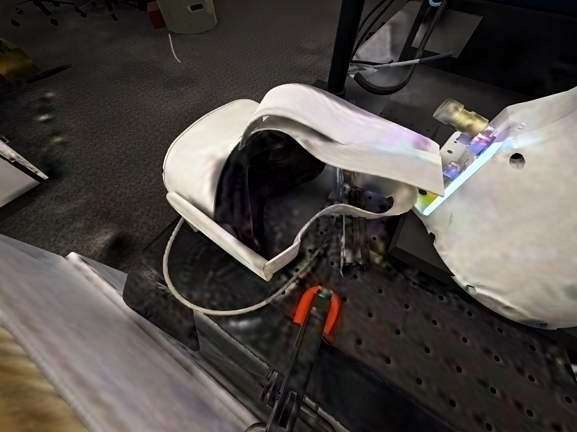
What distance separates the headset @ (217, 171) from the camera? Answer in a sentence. The depth is 6.9 inches.
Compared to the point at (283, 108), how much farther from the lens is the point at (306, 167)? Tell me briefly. Around 4.4 inches deeper.
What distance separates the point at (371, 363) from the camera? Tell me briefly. Roughly 6.6 inches from the viewpoint.
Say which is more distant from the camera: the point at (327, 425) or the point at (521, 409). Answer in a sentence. The point at (327, 425) is the more distant one.
